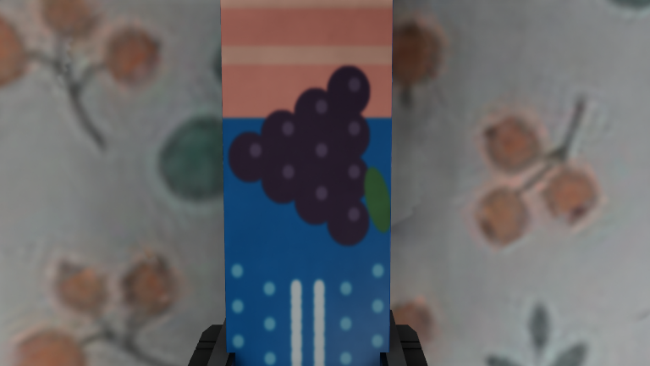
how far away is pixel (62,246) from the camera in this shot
219 mm
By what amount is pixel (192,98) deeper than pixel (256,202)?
63 mm
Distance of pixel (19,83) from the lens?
213 mm
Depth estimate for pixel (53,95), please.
214 mm
